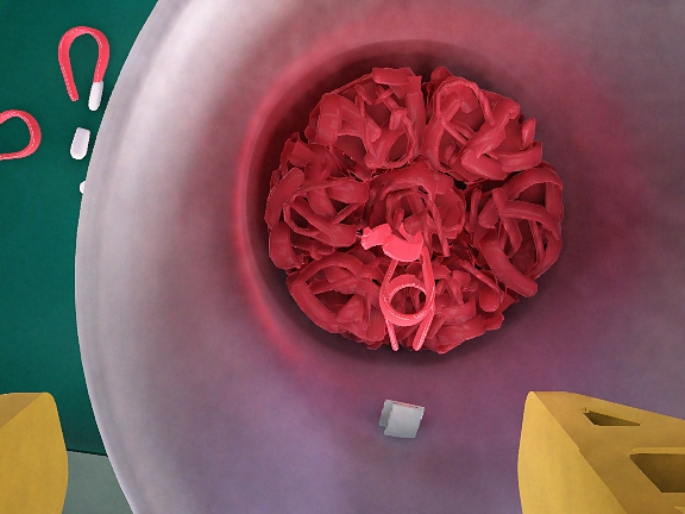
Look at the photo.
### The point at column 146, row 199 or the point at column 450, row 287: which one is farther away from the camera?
point at column 450, row 287

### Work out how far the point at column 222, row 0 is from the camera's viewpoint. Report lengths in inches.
5.8

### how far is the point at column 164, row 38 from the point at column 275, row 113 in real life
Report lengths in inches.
9.2

